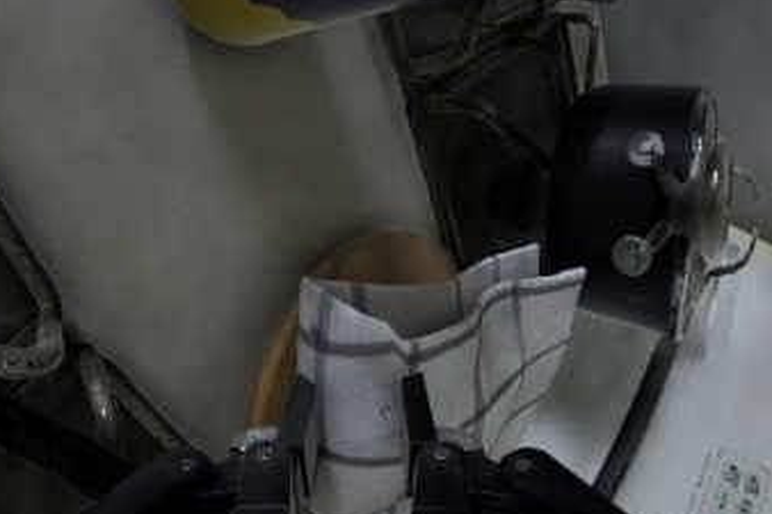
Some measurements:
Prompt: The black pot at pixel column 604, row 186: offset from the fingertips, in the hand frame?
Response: right by 0.128m, then up by 0.057m, then forward by 0.098m

